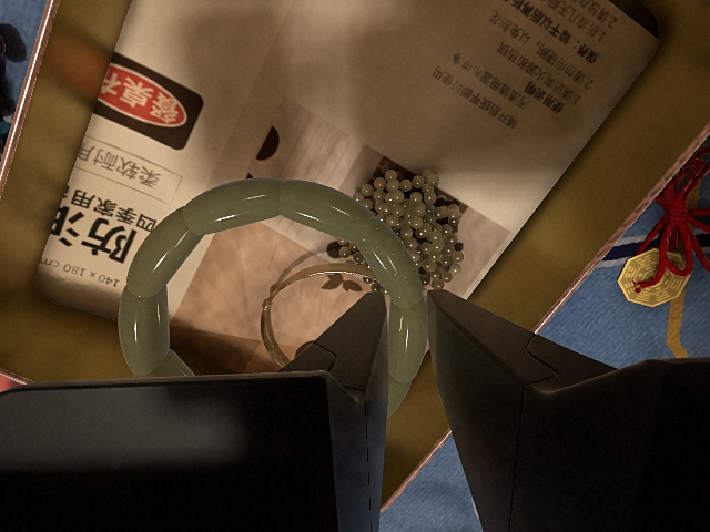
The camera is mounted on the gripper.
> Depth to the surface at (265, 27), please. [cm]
I'd estimate 15.0 cm.
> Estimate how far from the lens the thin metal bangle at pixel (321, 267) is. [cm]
I'd estimate 16.8 cm.
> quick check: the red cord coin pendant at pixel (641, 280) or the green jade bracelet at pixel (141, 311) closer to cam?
The green jade bracelet is nearer the lens.
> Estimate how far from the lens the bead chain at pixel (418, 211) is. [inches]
6.4 in, roughly.
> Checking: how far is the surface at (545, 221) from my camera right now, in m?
The surface at (545, 221) sits about 0.167 m away.
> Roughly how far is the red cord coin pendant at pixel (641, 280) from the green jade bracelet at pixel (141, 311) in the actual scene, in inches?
Close to 7.1 in.
